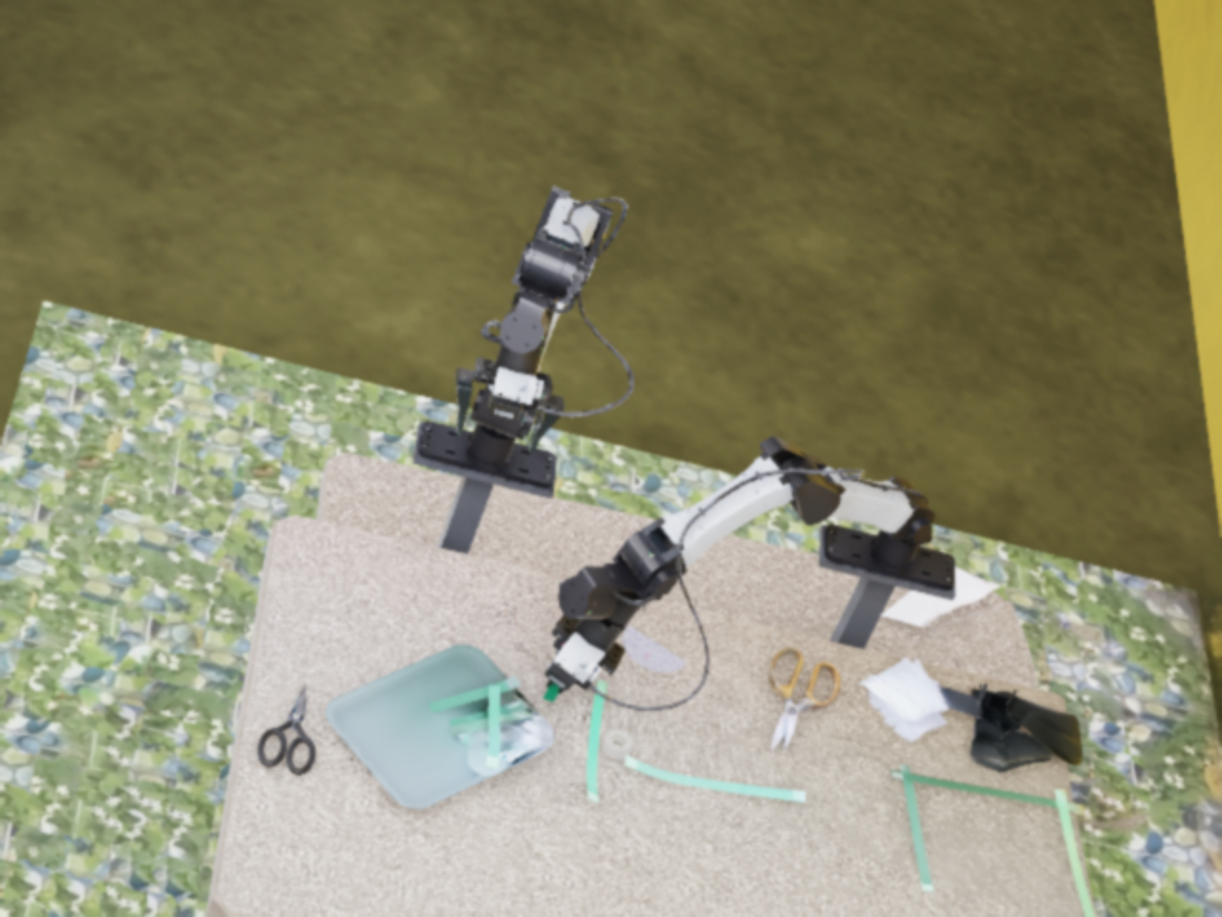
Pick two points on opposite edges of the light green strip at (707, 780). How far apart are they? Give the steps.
Actual size ~ 26.4 cm
Edges: (624, 763), (805, 800)
Apparent size = sqrt((805 - 624)**2 + (800 - 763)**2) = 185 px
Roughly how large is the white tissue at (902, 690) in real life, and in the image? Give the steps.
Actual size ~ 11.1 cm
Edges: (889, 667), (925, 731)
Apparent size = sqrt((925 - 889)**2 + (731 - 667)**2) = 73 px
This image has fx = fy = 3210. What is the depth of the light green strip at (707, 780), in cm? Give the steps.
Distance = focal length * actual size / apparent size = 3210 * 26.4 / 185 = 458.1 cm
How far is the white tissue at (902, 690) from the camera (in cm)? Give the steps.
Distance = focal length * actual size / apparent size = 3210 * 11.1 / 73 = 488.1 cm
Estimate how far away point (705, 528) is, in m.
4.374
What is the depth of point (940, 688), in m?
4.726
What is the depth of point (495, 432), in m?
4.615
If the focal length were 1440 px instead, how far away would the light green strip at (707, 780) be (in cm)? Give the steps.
Distance = focal length * actual size / apparent size = 1440 * 26.4 / 185 = 205.5 cm
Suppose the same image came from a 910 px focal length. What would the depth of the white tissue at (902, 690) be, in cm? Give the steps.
Distance = focal length * actual size / apparent size = 910 * 11.1 / 73 = 138.4 cm
